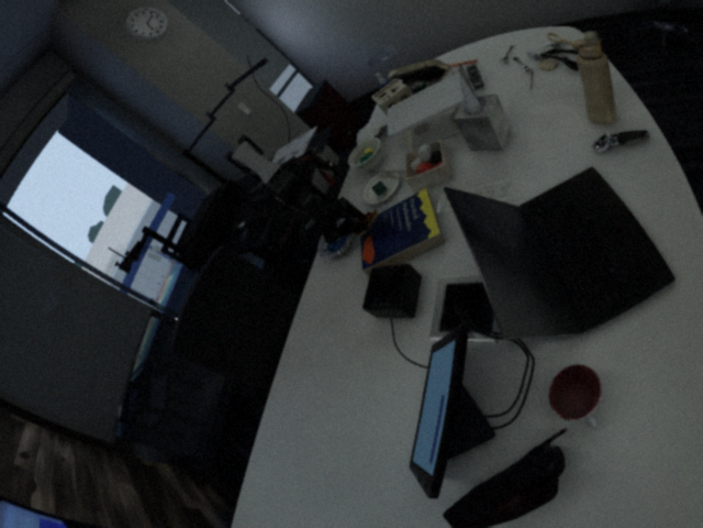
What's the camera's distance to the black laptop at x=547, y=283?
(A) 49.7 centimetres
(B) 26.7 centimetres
(A) 49.7 centimetres
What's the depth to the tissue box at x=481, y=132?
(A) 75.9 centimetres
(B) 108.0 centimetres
(A) 75.9 centimetres
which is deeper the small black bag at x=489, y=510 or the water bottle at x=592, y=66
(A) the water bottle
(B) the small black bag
(A) the water bottle
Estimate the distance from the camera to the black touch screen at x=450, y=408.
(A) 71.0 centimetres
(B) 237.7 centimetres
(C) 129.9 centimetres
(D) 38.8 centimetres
(D) 38.8 centimetres
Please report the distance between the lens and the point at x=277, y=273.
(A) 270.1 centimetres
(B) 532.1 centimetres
(A) 270.1 centimetres
